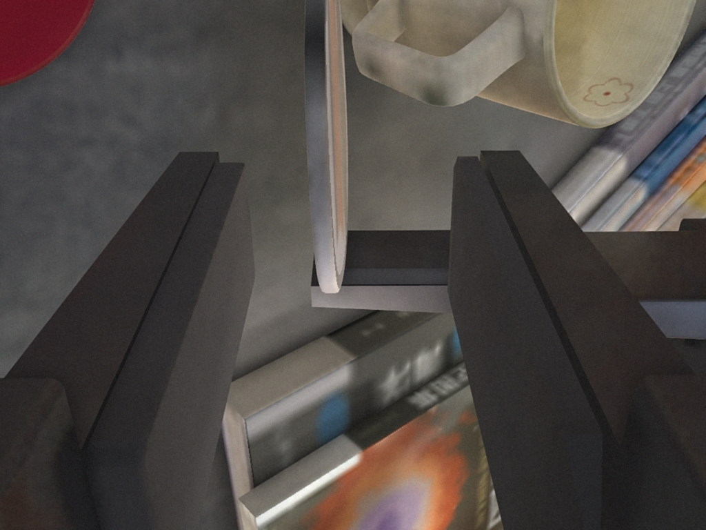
Pixel [271, 408] has a depth from the camera of 31 cm.
A string stretched from pixel [271, 408] to pixel [394, 9] would measure 17 cm.
The estimated distance from the fridge magnet at [320, 48] to pixel [431, 517] is 37 cm.
The fridge magnet at [320, 48] sits 8 cm from the camera.
Pixel [337, 138] is at a depth of 10 cm.
The range offset of pixel [394, 9] beyond pixel [408, 252] is 12 cm.
The actual distance between pixel [408, 252] and pixel [401, 41] is close to 16 cm.
